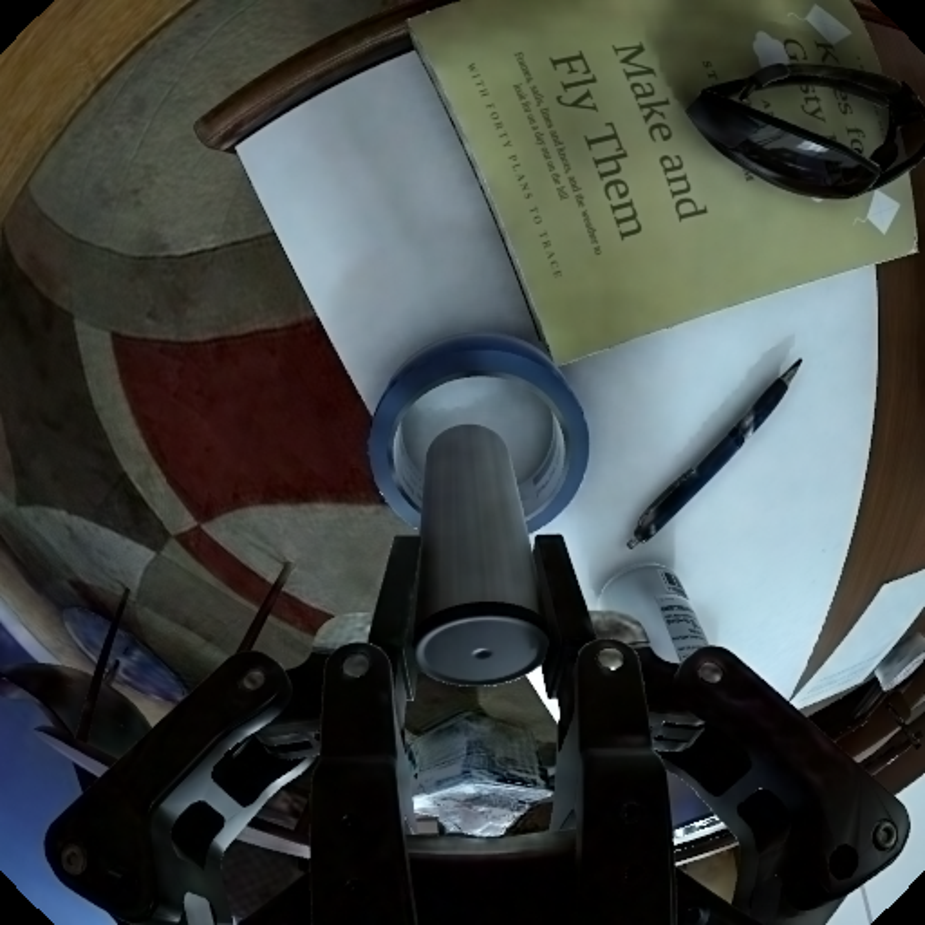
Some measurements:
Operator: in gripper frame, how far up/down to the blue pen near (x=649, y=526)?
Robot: down by 5.2 cm
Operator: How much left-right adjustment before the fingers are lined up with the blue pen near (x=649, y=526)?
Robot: right by 9.8 cm
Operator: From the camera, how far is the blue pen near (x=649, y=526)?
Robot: about 21.5 cm
